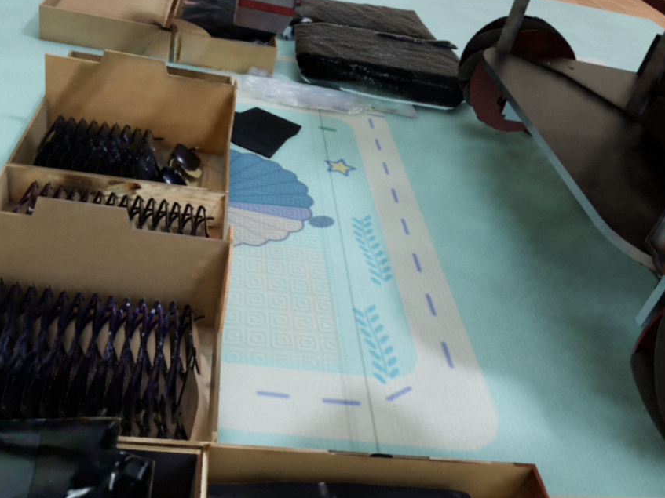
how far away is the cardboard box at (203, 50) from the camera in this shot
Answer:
106.4 cm
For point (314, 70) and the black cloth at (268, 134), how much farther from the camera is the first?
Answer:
16.7 cm
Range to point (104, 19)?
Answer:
101.9 cm
